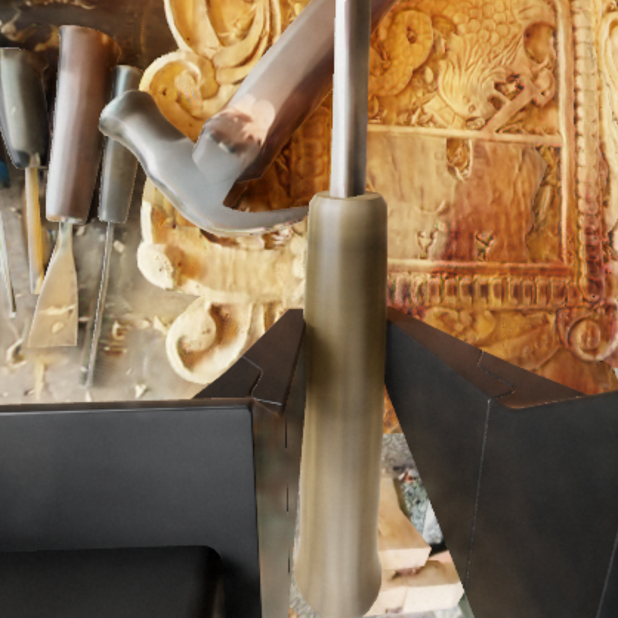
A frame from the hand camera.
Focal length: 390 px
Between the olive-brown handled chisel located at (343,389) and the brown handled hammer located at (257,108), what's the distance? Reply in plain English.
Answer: I get 15.8 cm.
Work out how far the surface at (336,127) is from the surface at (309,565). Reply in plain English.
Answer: Roughly 11.8 cm.
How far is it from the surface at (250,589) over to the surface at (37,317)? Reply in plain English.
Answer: Roughly 28.1 cm.
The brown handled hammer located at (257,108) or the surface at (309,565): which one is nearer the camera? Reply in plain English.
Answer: The surface at (309,565) is the nearer one.
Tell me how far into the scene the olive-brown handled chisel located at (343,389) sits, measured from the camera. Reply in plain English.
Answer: Around 9.7 cm.
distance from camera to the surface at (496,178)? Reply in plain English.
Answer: Depth: 24.4 cm.
